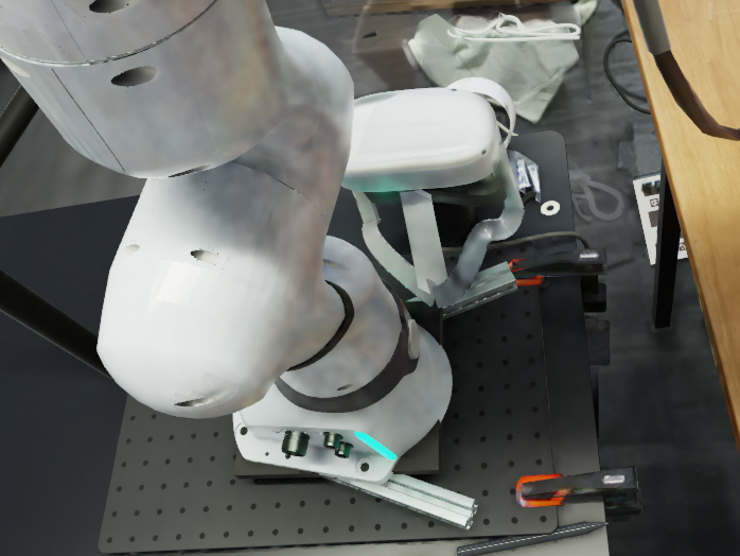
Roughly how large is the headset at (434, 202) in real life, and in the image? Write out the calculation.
Actual size ≈ 19.7 cm
Edge pixels: (400, 90), (463, 294)
Apparent size = √((463 - 400)² + (294 - 90)²) = 214 px
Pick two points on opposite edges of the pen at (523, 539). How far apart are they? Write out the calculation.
Actual size ≈ 13.9 cm
Edge pixels: (457, 553), (608, 523)
Apparent size = √((608 - 457)² + (553 - 523)²) = 154 px
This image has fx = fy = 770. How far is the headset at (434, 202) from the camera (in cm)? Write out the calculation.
Distance from the camera = focal length · actual size / apparent size = 770 · 19.7 / 214 = 70.9 cm
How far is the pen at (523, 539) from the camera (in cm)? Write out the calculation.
Distance from the camera = focal length · actual size / apparent size = 770 · 13.9 / 154 = 69.5 cm
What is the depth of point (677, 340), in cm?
160.3
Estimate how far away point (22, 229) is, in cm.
106.0
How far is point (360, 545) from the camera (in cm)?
73.7
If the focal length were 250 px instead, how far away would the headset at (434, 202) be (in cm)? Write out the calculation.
Distance from the camera = focal length · actual size / apparent size = 250 · 19.7 / 214 = 23.0 cm
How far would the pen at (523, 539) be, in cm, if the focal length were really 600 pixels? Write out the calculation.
Distance from the camera = focal length · actual size / apparent size = 600 · 13.9 / 154 = 54.2 cm
